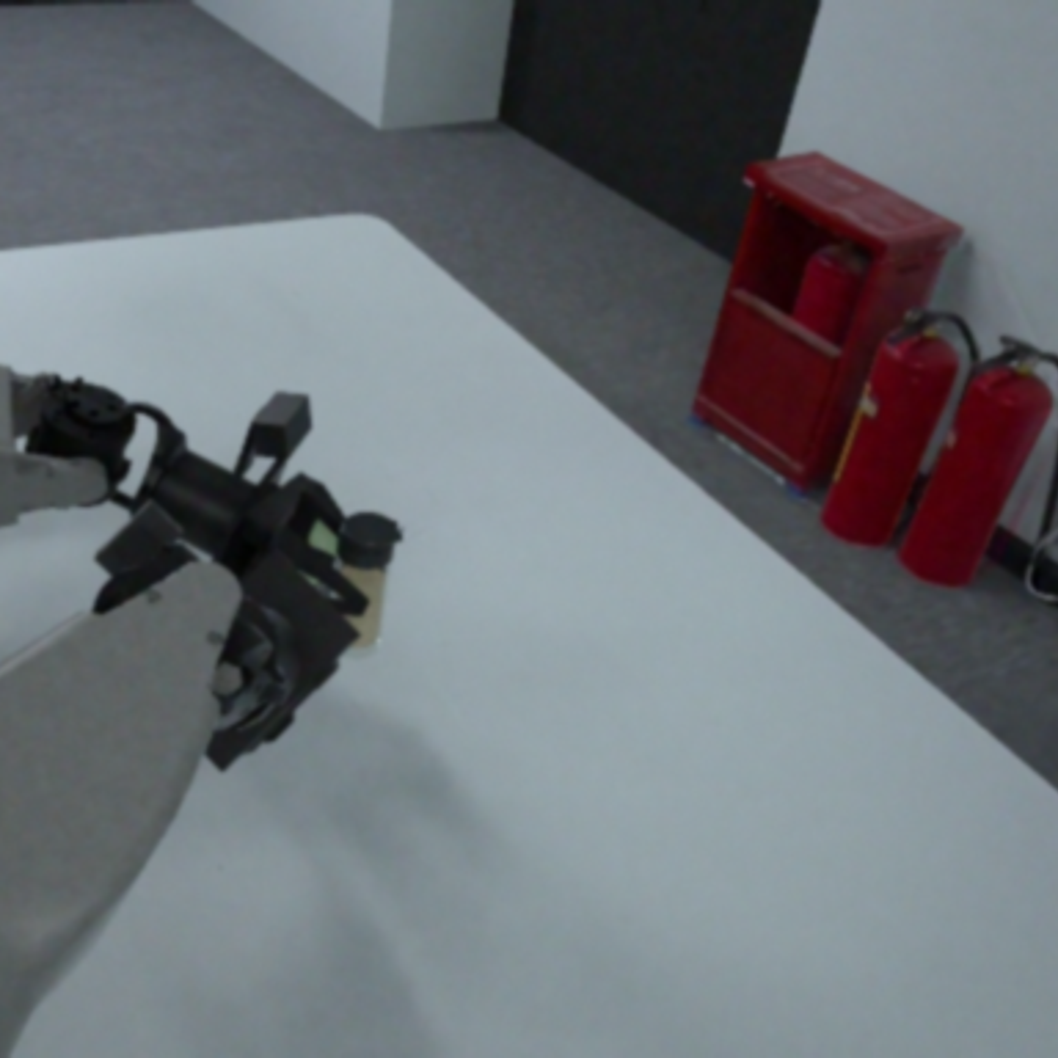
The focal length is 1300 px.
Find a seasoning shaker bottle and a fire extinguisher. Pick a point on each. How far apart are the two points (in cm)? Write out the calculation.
Seasoning shaker bottle: pixel (373, 577), depth ≈ 84.4 cm
Fire extinguisher: pixel (1009, 403), depth ≈ 229.6 cm
Offset across the image ≈ 108.8 cm
Depth offset = 229.6 − 84.4 = 145.2 cm
Straight-line distance = √(offset across the image² + depth offset²) = √(108.8² + 145.2²) = 181.4 cm
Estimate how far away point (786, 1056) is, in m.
0.718
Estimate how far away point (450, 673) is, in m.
0.943
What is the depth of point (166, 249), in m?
1.471
